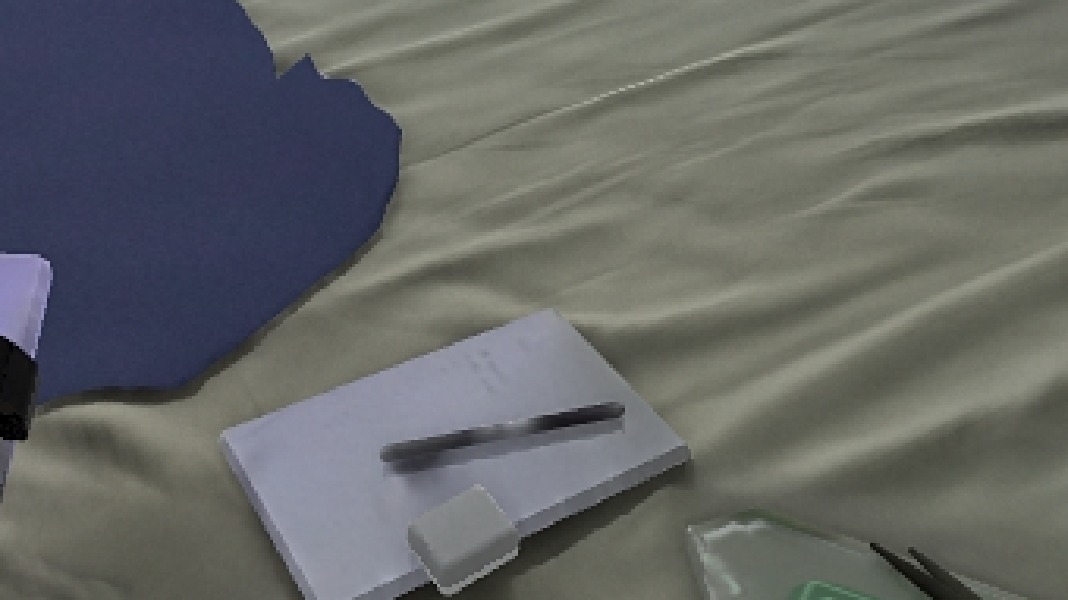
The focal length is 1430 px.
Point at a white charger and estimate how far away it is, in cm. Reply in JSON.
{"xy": [444, 551], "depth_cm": 71.6}
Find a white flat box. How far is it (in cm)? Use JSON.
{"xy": [519, 372], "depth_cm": 82.8}
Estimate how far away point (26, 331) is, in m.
0.721
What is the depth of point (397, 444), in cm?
78.3
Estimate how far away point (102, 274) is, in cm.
92.2
